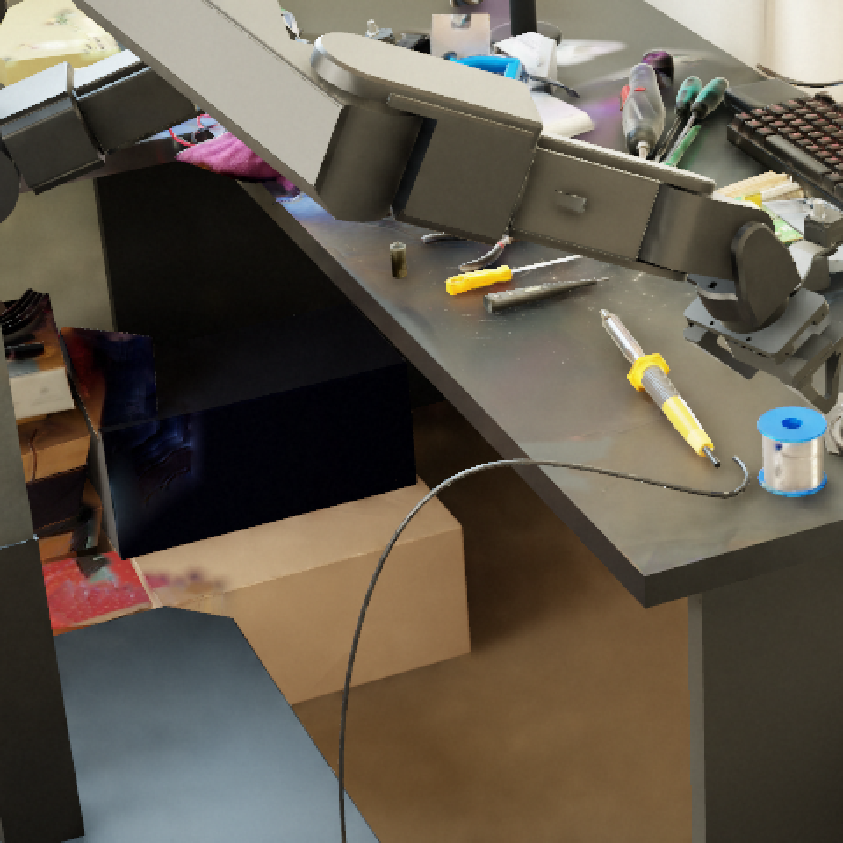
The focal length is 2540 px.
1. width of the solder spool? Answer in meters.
Roughly 0.05 m.
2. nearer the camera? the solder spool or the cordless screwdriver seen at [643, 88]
The solder spool.
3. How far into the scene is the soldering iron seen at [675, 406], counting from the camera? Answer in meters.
Roughly 2.17 m.
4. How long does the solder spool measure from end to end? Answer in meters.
Roughly 0.07 m.
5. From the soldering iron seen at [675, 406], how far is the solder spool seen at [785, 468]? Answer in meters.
Roughly 0.15 m.
